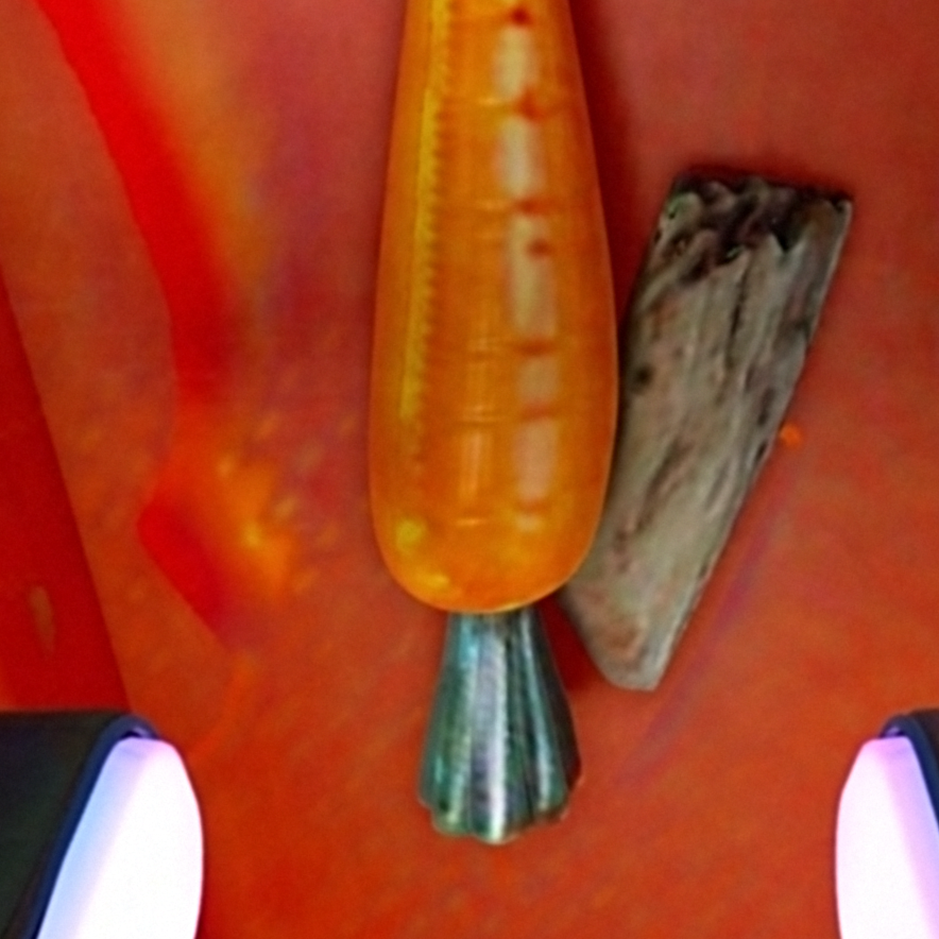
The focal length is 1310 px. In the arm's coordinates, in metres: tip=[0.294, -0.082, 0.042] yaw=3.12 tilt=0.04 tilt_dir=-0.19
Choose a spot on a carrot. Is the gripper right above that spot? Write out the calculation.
Carrot: pixel (489, 56)
Going straight down, the gripper lands at: (546, 525)
Gap right in the image ≈ -0.005 m
Gap up in the image ≈ 0.047 m
Image right, in the arm's axes = (cos(yaw), sin(yaw)) = (cos(3.12), sin(3.12)) = (-1.000, 0.022)
Image up, in the arm's axes = (-sin(yaw), cos(yaw)) = (-0.022, -1.000)
Move = gap right · image right + gap up · image up = -0.005 · (-1.000, 0.022) + 0.047 · (-0.022, -1.000) = (0.004, -0.047) m
Goal = tip + move = (0.294, -0.082) + (0.004, -0.047) = (0.298, -0.129) m
Distance to move = √(0.004² + (-0.047)²) = 0.047 m
Lined up (within 0.02 m)? 0.047 ≥ 0.02, so no
